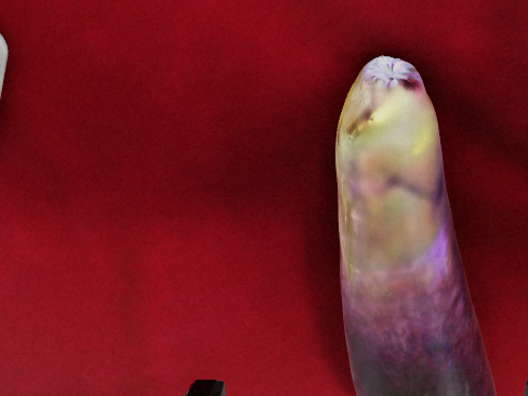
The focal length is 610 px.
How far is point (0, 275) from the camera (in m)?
0.222
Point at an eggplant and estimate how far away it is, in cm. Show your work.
Location: (391, 302)
Edge pixels: (340, 279), (460, 253)
Apparent span = √((460 − 340)² + (279 − 253)²) = 123 px
Real span ≈ 3.3 cm
Distance = focal length × real span / apparent span = 610 × 3.3 / 123 = 16.4 cm
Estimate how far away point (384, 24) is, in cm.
14.8
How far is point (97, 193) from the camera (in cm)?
19.2
